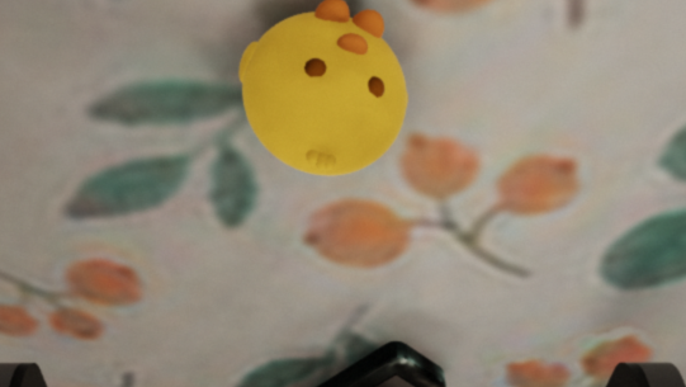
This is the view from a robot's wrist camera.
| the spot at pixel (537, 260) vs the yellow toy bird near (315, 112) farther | spot at pixel (537, 260) |
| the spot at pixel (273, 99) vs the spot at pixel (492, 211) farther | spot at pixel (492, 211) |
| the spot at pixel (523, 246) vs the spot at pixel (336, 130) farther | spot at pixel (523, 246) |
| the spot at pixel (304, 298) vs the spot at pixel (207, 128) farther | spot at pixel (304, 298) |
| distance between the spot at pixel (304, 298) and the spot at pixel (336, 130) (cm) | 10 |
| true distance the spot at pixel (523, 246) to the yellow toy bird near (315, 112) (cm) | 10 |
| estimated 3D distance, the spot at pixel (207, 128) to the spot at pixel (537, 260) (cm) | 11 |
